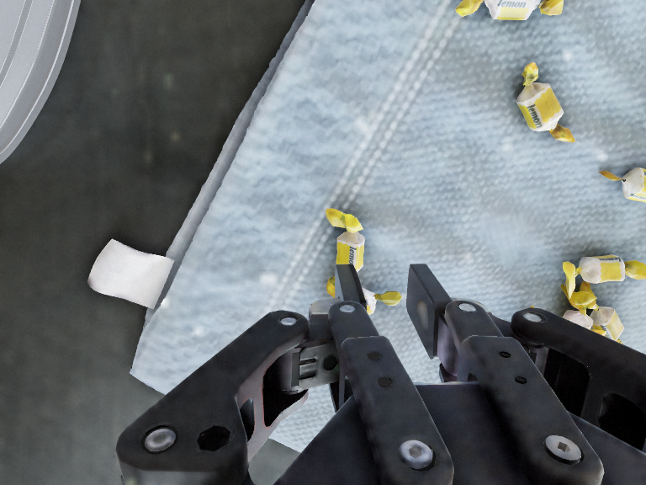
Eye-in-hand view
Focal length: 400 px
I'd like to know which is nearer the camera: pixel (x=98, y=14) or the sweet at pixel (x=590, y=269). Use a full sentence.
Depth-wise, of pixel (x=98, y=14) and the sweet at pixel (x=590, y=269), the nearer is pixel (x=98, y=14).

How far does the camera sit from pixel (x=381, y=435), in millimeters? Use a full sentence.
The depth of pixel (x=381, y=435) is 71 millimeters.

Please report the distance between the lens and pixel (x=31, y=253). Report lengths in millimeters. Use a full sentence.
Pixel (x=31, y=253) is at a depth of 231 millimeters.

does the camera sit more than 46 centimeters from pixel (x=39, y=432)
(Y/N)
N

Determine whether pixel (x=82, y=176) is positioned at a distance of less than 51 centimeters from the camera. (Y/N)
Y

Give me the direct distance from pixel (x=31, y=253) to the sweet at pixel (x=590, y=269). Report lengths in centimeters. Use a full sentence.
Pixel (x=31, y=253) and the sweet at pixel (x=590, y=269) are 32.2 centimeters apart.

